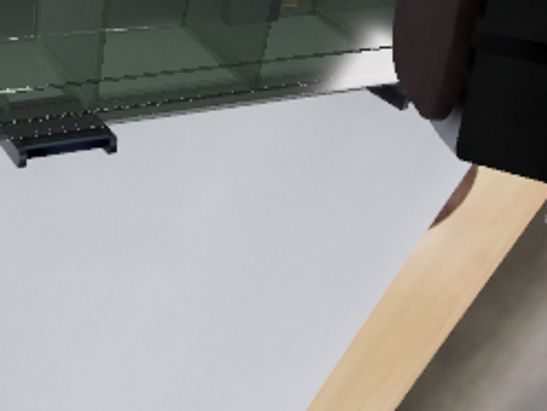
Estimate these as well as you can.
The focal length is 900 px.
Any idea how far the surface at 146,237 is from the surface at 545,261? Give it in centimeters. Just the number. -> 177.8
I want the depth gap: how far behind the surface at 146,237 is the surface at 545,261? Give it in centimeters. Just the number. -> 167.6
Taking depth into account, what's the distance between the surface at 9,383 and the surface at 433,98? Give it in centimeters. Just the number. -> 23.8
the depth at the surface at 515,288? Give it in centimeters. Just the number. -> 199.0
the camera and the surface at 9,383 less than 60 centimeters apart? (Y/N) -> Y.
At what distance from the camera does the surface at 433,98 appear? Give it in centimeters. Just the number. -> 12.8
